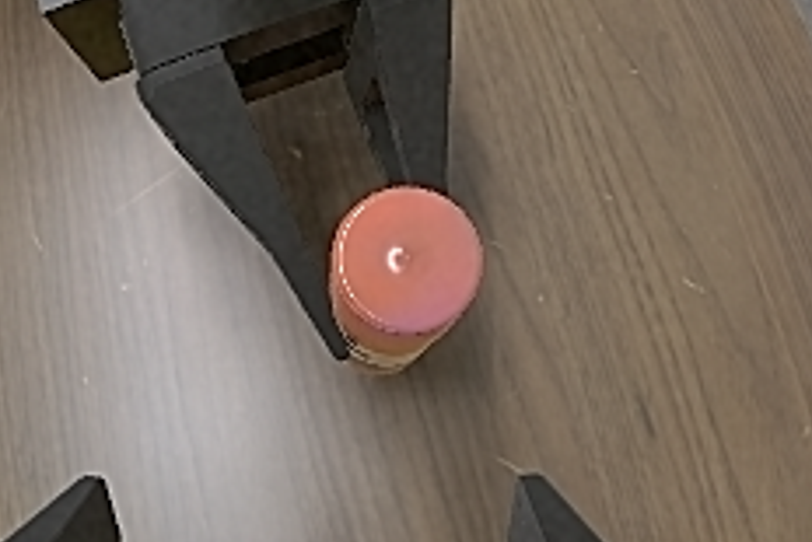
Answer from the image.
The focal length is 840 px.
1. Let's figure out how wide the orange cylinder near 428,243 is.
About 2.6 centimetres.
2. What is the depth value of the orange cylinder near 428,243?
About 14.7 centimetres.
